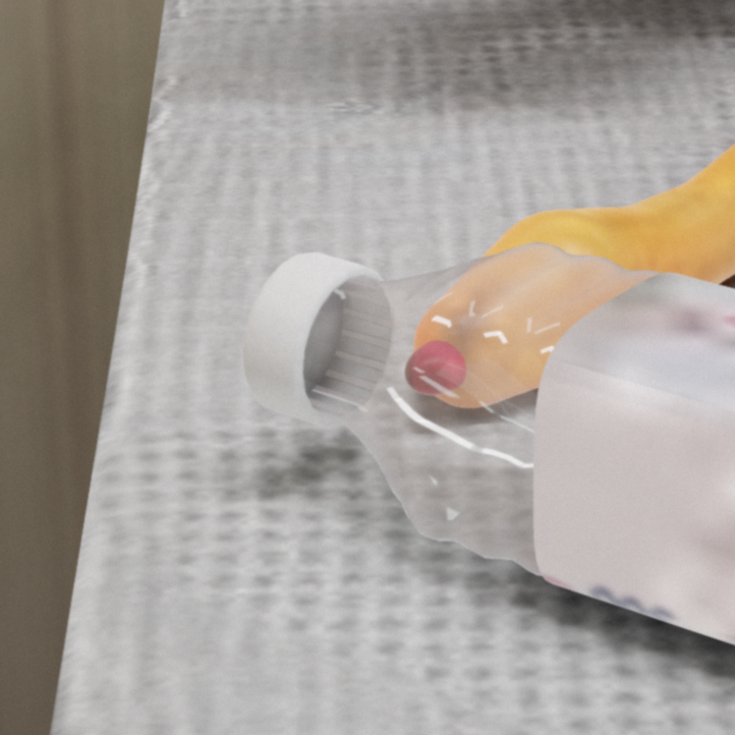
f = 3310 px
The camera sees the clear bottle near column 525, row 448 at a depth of 54.4cm.
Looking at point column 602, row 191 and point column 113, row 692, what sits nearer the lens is point column 113, row 692.
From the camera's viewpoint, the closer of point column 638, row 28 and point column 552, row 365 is point column 552, row 365.
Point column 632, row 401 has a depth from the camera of 52.9cm.
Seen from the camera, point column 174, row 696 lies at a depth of 53.3cm.
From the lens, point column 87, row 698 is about 53.4cm away.
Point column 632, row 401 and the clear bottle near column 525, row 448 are 2.4cm apart.
